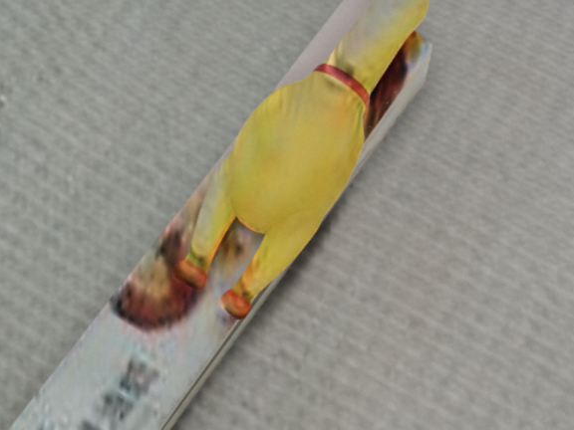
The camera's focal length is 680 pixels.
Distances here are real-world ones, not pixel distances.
Input: Distance of pixel (545, 283) relative to pixel (434, 229)? Tell me briefly.
Output: Straight-line distance, pixel (434, 229) to pixel (545, 283): 0.053 meters.
Input: What's the distance from my viewpoint to pixel (434, 229)? Use a full sentence.
Output: The photo places pixel (434, 229) at a depth of 0.301 meters.
Input: What is the distance between the camera and the yellow rubber chicken at (282, 133)? Use a full sentence.
Output: The distance between the camera and the yellow rubber chicken at (282, 133) comes out to 0.242 meters.
Input: From the yellow rubber chicken at (282, 133), how far is pixel (449, 235)? Use a full sentence.
Output: The 3D distance between the yellow rubber chicken at (282, 133) and pixel (449, 235) comes to 0.101 meters.
Input: Looking at this photo, is pixel (545, 283) or pixel (185, 284) farther from where the picture was taken? Use a full sentence.
Output: Comparing pixel (545, 283) with pixel (185, 284), the object at greater depth is pixel (545, 283).
